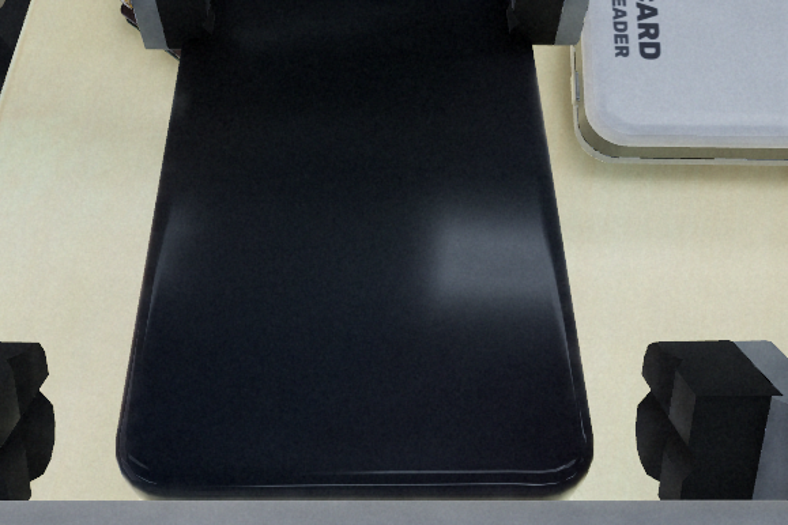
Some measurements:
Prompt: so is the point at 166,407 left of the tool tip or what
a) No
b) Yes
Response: b

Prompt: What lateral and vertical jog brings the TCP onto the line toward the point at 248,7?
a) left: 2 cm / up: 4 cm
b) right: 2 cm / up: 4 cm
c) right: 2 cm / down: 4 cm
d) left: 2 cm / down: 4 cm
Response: a

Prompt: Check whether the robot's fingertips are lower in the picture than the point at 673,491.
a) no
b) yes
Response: a

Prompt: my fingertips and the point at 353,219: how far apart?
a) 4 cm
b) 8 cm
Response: a

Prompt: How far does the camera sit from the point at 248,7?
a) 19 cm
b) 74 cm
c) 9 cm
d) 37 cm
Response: a

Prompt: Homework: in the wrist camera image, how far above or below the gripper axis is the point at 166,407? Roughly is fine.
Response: down: 1 cm

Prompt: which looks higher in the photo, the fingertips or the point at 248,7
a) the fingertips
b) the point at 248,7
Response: b

